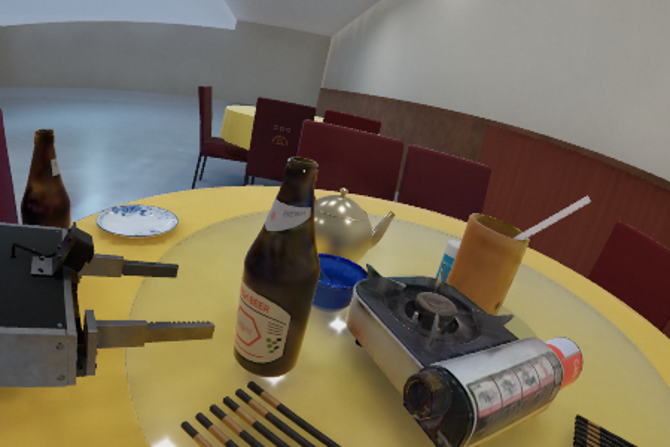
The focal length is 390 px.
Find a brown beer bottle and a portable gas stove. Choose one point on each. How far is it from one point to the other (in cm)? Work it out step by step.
Brown beer bottle: pixel (265, 288), depth ≈ 34.2 cm
Portable gas stove: pixel (422, 316), depth ≈ 43.2 cm
Offset across the image ≈ 17.6 cm
Depth offset = 43.2 − 34.2 = 9.0 cm
Distance = √(offset across the image² + depth offset²) = √(17.6² + 9.0²) = 19.8 cm
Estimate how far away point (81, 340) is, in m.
0.22
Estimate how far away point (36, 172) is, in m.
0.40
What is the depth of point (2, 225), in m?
0.27
